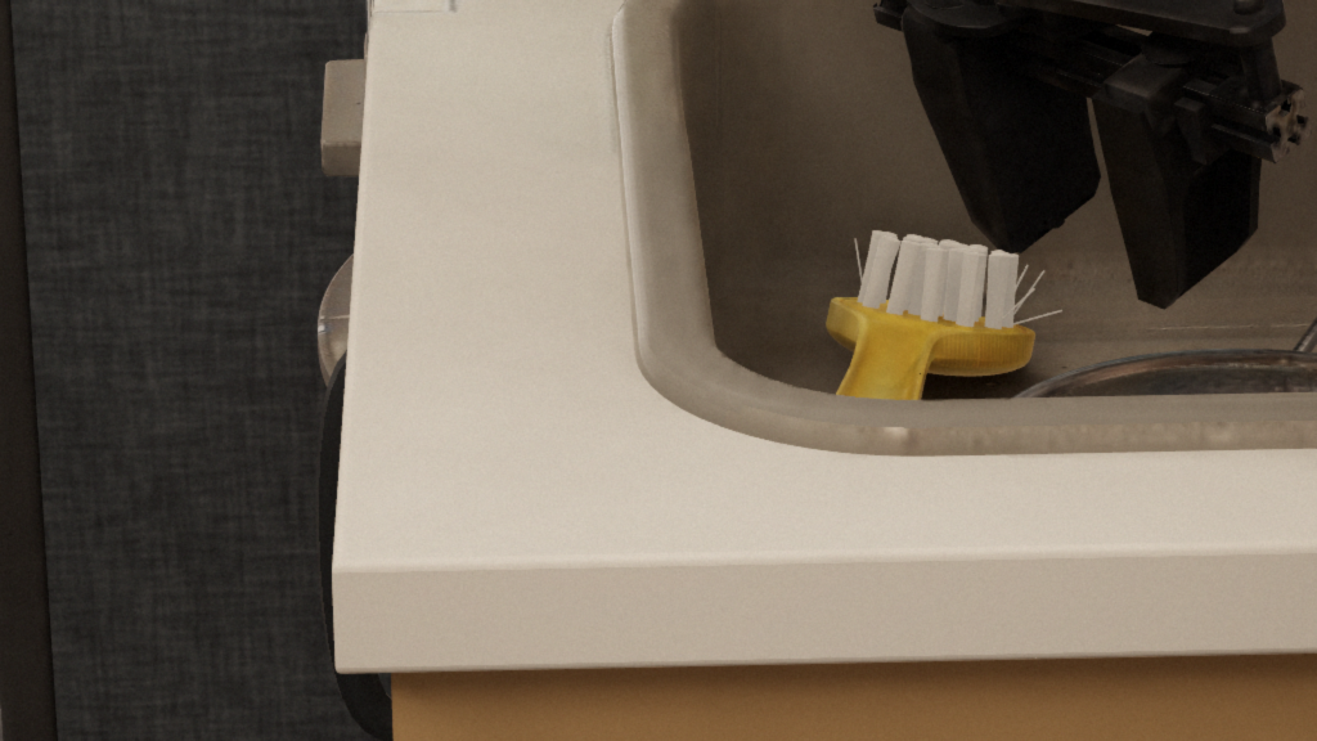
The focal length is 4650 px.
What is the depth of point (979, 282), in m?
0.90
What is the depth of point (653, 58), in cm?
87.8
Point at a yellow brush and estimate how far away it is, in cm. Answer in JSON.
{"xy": [949, 317], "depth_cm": 90.2}
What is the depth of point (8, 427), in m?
1.47
